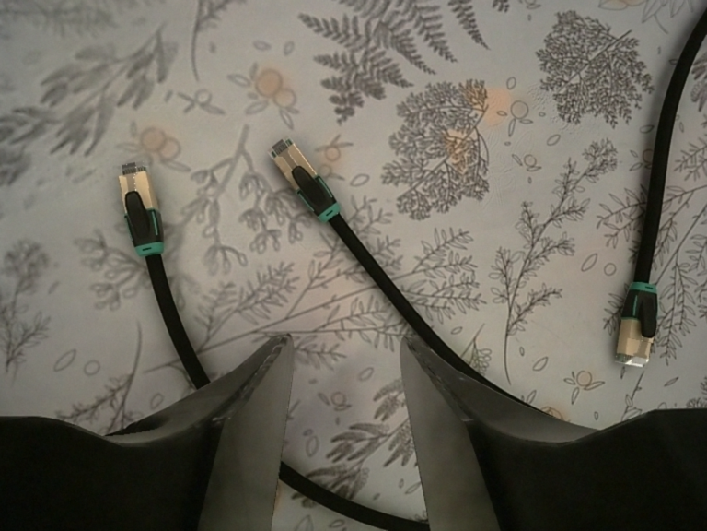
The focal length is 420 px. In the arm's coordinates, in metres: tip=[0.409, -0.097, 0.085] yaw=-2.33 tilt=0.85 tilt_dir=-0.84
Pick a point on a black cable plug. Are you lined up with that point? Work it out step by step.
Black cable plug: at (143, 206)
Spot straight below the gripper: (335, 317)
Offset right in the picture ~ -0.079 m
Offset up in the picture ~ 0.047 m
Picture right, in the arm's axes = (cos(yaw), sin(yaw)) = (cos(-2.33), sin(-2.33)) = (-0.688, -0.725)
Picture up, in the arm's axes = (-sin(yaw), cos(yaw)) = (0.725, -0.688)
Move = offset right * picture right + offset up * picture up = -0.079 * (-0.688, -0.725) + 0.047 * (0.725, -0.688) = (0.088, 0.025) m
New position = tip + move = (0.409, -0.097) + (0.088, 0.025) = (0.497, -0.072) m
Length of the move = sqrt(0.088**2 + 0.025**2) = 0.091 m
Lined up (within 0.02 m)? 0.091 >= 0.02, so no
